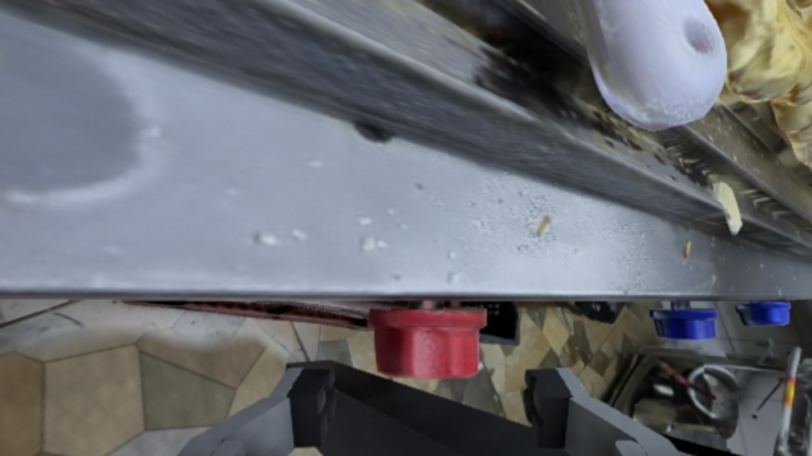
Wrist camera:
**Using the camera on my hand, how far up or down is the surface at (x=589, y=107) from where I point?**
Nudge it 0.096 m up.

**Gripper needs to go left or right to reach the surface at (x=589, y=107)?**
Right, I think.

**Move the jaws to point at the surface at (x=785, y=140): how far each way?**
0.299 m to the right and 0.093 m up, then it's aligned.

